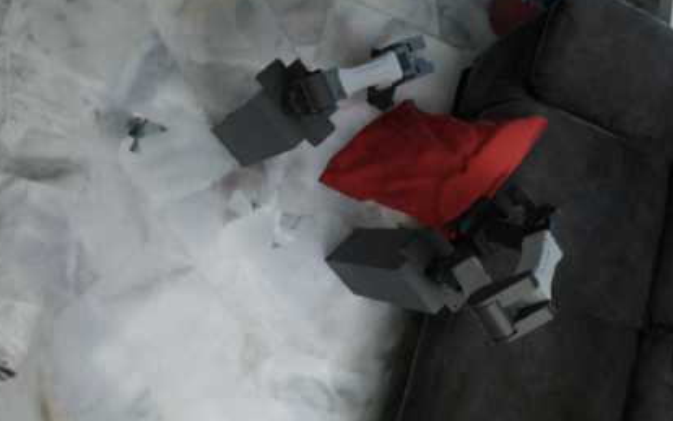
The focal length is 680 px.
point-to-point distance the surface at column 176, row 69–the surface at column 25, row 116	0.41 m.
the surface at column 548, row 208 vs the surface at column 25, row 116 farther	The surface at column 25, row 116.
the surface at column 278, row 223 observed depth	1.96 m.
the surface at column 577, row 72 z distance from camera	1.66 m.
